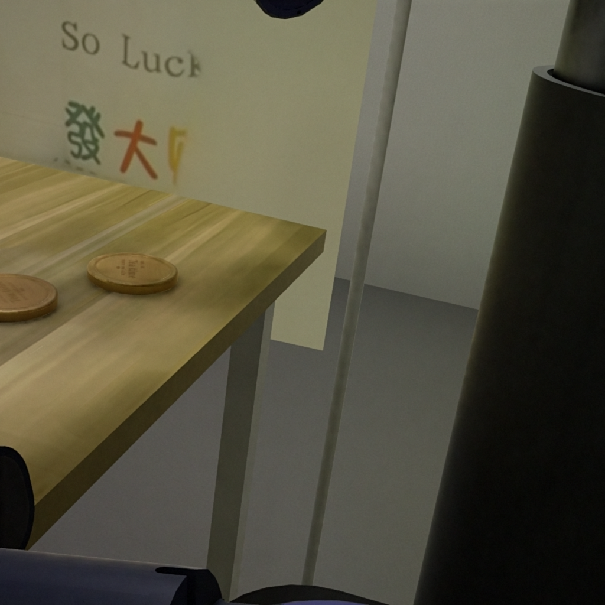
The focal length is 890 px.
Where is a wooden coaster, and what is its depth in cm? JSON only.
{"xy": [149, 280], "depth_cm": 73.9}
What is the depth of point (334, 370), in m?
2.313
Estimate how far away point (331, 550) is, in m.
1.634
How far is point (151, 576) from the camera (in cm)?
24.6
